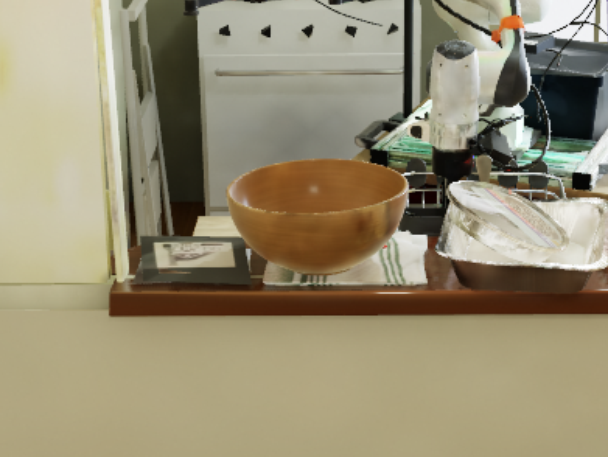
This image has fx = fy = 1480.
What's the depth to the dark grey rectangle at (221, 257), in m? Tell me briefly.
The camera is 2.33 meters from the dark grey rectangle at (221, 257).
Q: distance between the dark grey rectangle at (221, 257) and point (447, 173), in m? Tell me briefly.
Roughly 0.50 meters.
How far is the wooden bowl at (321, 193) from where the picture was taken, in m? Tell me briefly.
Approximately 2.42 meters.
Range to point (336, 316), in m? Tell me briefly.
It's roughly 2.28 meters from the lens.
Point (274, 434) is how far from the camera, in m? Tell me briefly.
Approximately 2.36 meters.
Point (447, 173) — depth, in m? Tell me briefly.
I'd say 2.62 meters.
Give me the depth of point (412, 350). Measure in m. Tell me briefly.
I'd estimate 2.30 meters.
